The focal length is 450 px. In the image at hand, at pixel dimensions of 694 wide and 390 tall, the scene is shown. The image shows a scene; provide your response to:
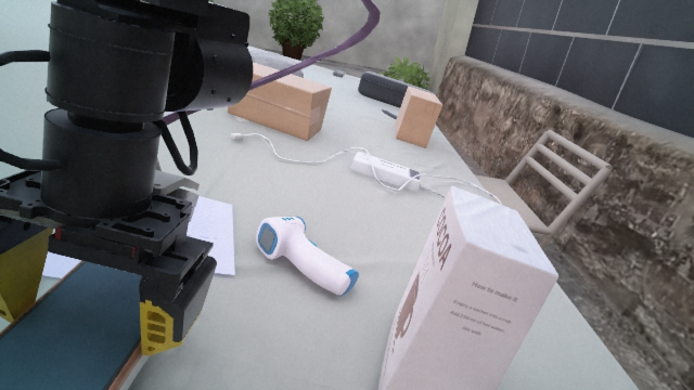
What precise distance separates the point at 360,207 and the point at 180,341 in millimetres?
509

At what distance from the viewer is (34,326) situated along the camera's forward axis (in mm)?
278

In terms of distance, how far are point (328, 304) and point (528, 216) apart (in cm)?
102.9

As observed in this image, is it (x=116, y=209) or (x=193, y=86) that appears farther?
(x=193, y=86)

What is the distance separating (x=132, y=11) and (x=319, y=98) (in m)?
0.830

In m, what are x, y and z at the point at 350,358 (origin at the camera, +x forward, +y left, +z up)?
(0.413, -0.004, -0.151)

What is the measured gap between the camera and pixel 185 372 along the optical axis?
0.347m

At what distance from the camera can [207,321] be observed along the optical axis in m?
0.405

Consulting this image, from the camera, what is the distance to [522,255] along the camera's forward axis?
321 mm

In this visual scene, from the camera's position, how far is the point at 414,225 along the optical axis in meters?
0.758

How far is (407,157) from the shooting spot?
46.39 inches

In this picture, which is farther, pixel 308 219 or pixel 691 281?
pixel 691 281

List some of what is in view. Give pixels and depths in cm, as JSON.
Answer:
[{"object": "brown cardboard box", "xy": [414, 119], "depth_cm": 132.0}, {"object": "white food box", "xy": [472, 302], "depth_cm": 32.2}]

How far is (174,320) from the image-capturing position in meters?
0.257

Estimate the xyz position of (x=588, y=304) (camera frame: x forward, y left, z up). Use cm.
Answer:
(163.2, -88.1, -40.2)

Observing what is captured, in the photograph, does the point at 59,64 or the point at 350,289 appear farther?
the point at 350,289

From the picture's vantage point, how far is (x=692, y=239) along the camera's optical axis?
53.05 inches

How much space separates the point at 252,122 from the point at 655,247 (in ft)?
4.383
